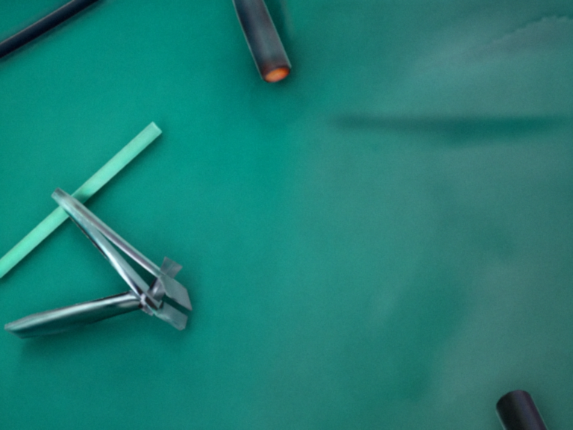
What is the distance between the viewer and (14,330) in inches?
17.51

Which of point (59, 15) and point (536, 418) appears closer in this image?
point (536, 418)

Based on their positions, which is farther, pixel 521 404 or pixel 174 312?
pixel 174 312

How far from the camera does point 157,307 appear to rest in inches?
16.53

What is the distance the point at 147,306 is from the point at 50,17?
11.5 cm

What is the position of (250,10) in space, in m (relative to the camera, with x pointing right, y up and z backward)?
(-0.010, 0.055, -0.449)

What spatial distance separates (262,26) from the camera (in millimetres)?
447

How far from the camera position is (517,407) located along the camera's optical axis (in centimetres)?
35.8

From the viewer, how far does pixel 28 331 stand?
0.446 metres

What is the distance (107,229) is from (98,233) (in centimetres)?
1.1

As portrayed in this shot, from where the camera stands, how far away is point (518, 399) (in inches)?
14.15

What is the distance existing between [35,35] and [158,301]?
11.3 centimetres

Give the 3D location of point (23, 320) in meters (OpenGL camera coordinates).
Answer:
(-0.069, -0.028, -0.441)

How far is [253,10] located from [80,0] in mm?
70

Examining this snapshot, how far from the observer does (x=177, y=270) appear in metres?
0.429

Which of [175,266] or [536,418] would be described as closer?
[536,418]

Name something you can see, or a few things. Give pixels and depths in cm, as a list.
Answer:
- pale green stick [130,154]: 45.9 cm

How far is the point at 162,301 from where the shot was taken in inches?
16.51
